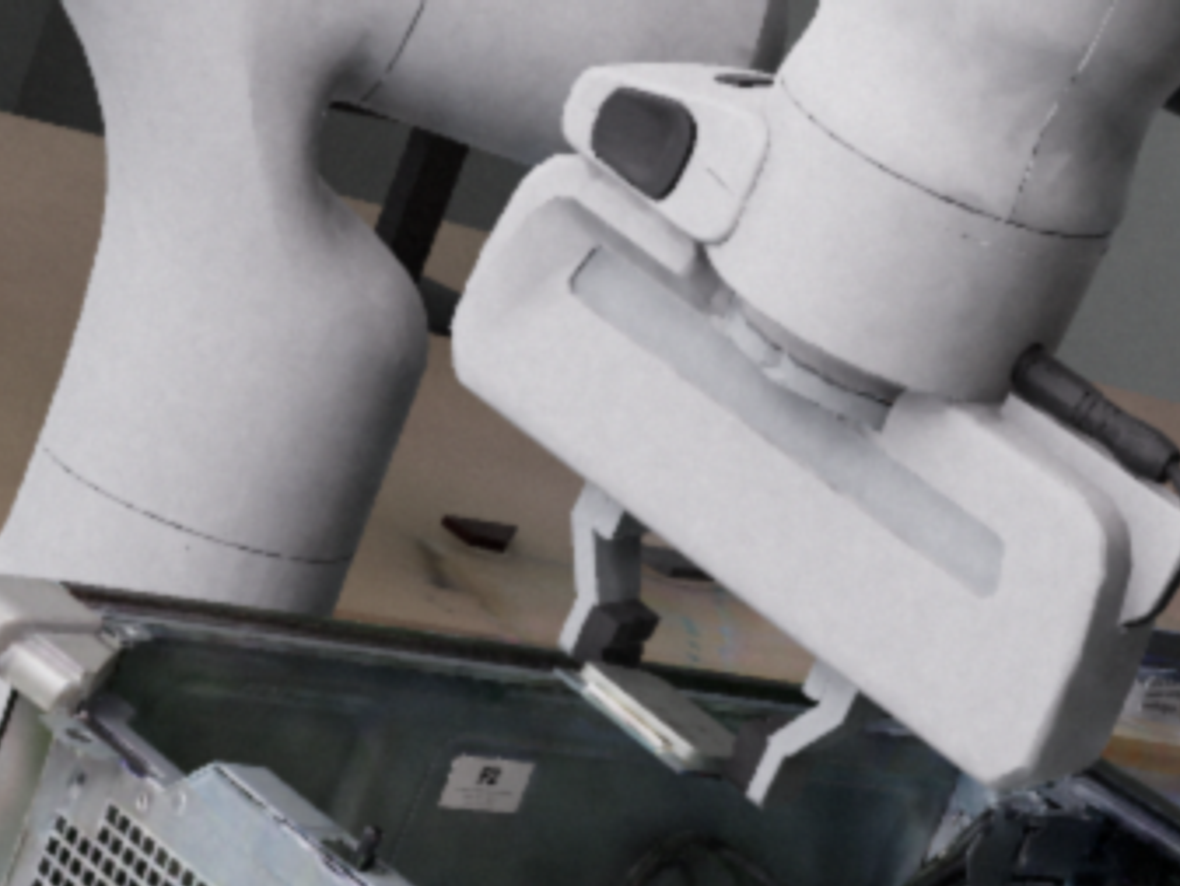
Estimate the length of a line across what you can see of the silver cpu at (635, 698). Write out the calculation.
Real span ≈ 4.3 cm
Edges: (589, 662), (720, 765)
Apparent span = √((720 − 589)² + (765 − 662)²) = 167 px
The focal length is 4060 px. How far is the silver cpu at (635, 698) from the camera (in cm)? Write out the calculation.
Distance from the camera = focal length × real span / apparent span = 4060 × 4.3 / 167 = 104.5 cm
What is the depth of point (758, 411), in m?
0.98
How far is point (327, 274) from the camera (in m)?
1.27
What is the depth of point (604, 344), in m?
1.00
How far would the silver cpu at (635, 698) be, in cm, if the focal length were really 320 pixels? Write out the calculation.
Distance from the camera = focal length × real span / apparent span = 320 × 4.3 / 167 = 8.2 cm
